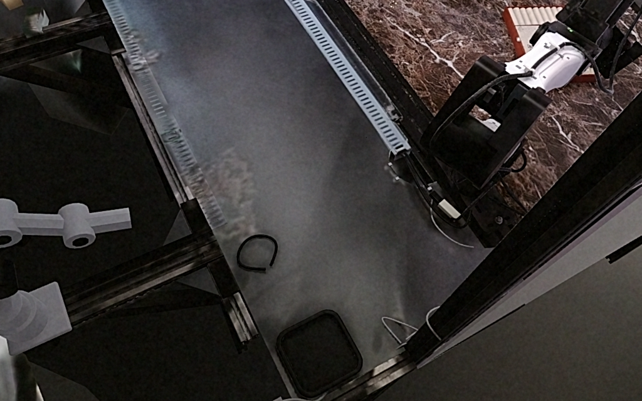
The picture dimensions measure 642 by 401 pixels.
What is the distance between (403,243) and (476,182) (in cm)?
31.5

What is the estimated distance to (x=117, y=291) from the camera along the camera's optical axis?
80.1cm

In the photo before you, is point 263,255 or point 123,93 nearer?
point 263,255

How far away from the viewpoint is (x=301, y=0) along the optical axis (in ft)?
3.788

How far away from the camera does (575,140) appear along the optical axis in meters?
1.020

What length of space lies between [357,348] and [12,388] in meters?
0.492

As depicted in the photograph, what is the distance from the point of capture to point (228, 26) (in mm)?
1101

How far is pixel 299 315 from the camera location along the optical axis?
808mm

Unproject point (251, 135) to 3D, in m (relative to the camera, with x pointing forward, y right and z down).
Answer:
(0.968, -0.132, -0.124)

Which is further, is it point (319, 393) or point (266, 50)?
point (266, 50)

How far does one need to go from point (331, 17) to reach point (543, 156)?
545 mm

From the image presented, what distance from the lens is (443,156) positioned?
59.8cm

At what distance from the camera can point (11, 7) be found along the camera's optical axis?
1.346 meters

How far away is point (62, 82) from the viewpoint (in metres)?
1.128

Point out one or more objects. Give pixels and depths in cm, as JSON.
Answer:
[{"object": "small tray", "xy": [330, 358], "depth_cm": 77.7}, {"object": "black cable", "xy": [263, 235], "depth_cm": 86.4}]

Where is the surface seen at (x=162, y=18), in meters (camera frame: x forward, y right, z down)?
(1.099, -0.344, -0.395)

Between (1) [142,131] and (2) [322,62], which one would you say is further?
(1) [142,131]

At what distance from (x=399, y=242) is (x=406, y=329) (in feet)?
0.497
